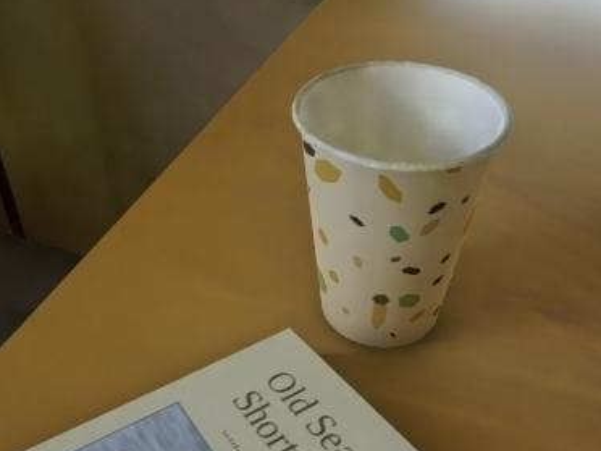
Between point (461,225) and the paper cup at (382,134), which is nearer the lens? point (461,225)
Estimate how far from the lens point (409,348) is. 32.6 cm
From where this photo was taken, how far away is point (139,333)? 33.4 cm
Range to point (395,112)? 32.5 cm
Camera distance of point (540,165)? 45.0 cm
Estimate the distance from the camera to point (65,312). 34.5 cm
